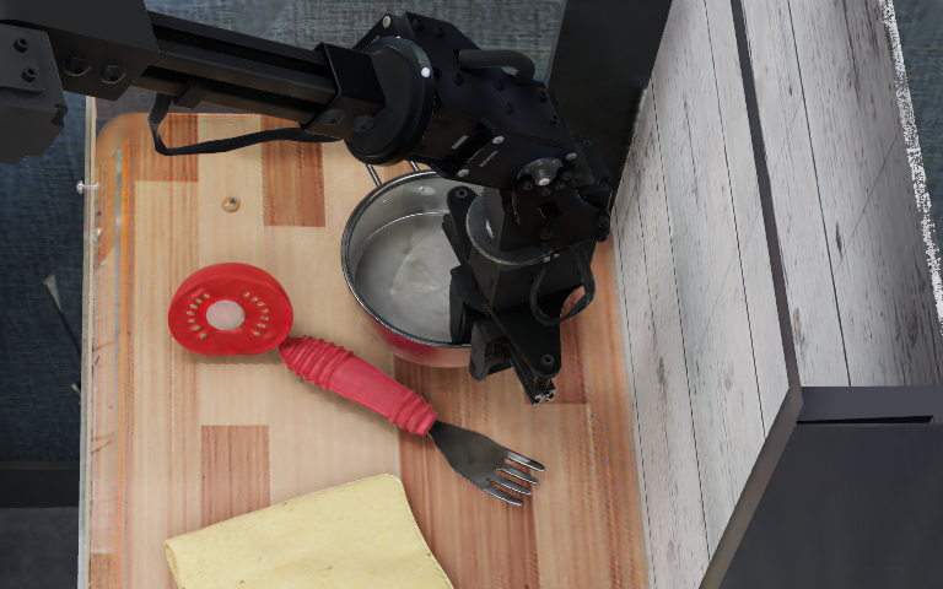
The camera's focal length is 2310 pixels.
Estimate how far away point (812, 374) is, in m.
0.770
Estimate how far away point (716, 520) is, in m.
0.913
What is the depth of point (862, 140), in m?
0.712
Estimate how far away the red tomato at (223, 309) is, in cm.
107.0
